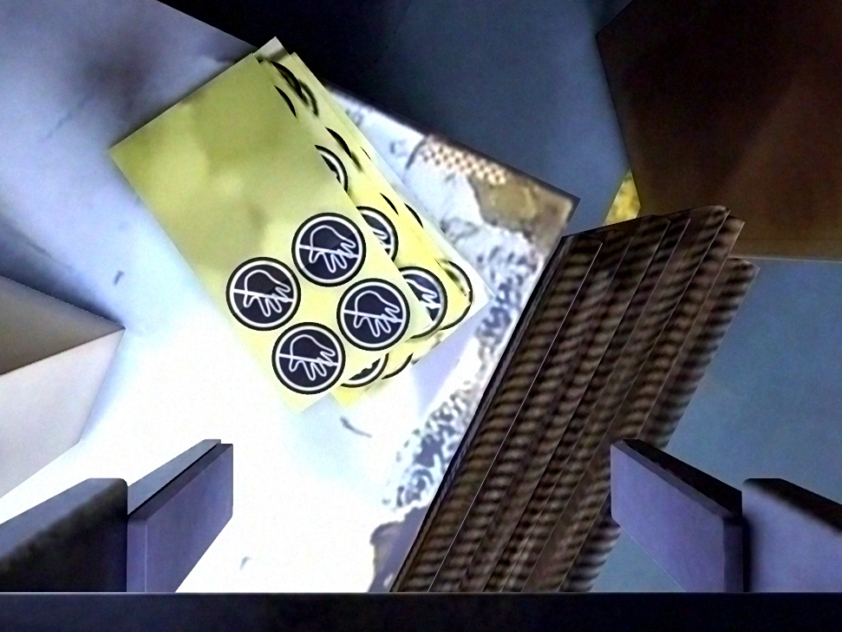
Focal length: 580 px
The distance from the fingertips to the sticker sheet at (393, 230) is 19.1 cm.
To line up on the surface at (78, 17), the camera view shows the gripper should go up.
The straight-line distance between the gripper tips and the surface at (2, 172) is 29.2 cm.
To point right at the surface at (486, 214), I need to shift 4.3 cm to the right and 8.9 cm up.
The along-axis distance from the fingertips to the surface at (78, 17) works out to 15.9 cm.
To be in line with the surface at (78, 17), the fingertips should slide 17.2 cm to the left.
